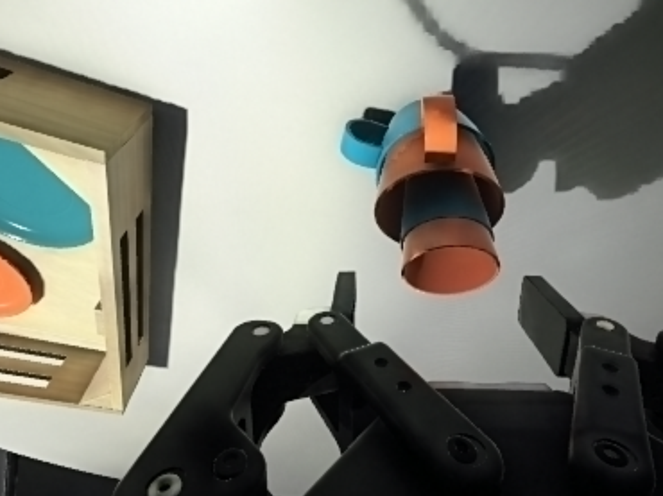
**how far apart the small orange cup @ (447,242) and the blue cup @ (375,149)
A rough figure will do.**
0.06 metres

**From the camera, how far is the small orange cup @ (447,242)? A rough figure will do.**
0.15 metres

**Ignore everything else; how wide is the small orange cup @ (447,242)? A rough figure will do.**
0.04 metres

